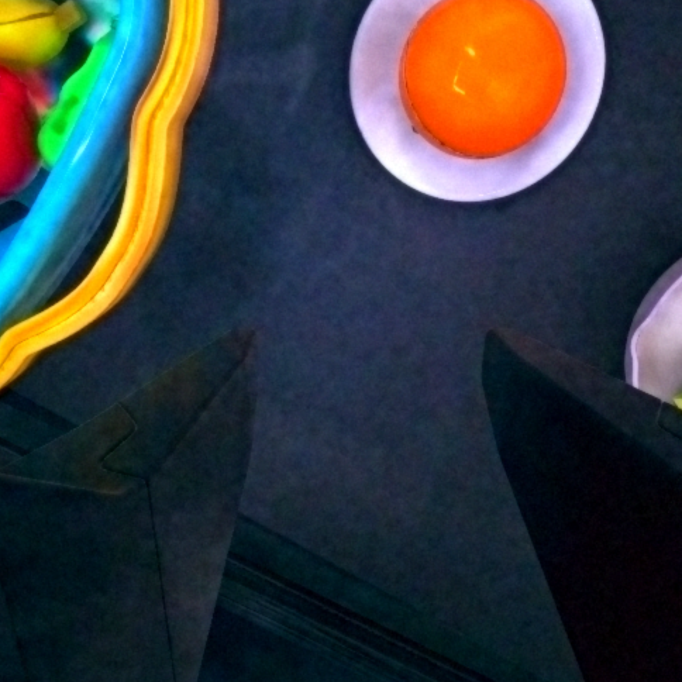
The segment joining the surface at (92,157) and the orange at pixel (458,57) has a length of 12.2 centimeters.
The orange at pixel (458,57) lies at roughly 20.4 centimeters from the camera.
The photo places the surface at (407,230) at a depth of 28.5 centimeters.
In the comparison between the surface at (197,358) and the surface at (321,523), the closer to the camera is the surface at (197,358).
Of the surface at (223,544) and the surface at (653,453), the more distant from the viewpoint is the surface at (223,544).
Looking at the surface at (631,52) and the surface at (92,157), the camera sits closer to the surface at (92,157).
The estimated distance from the surface at (321,523) to the surface at (653,453) is 30.0 centimeters.
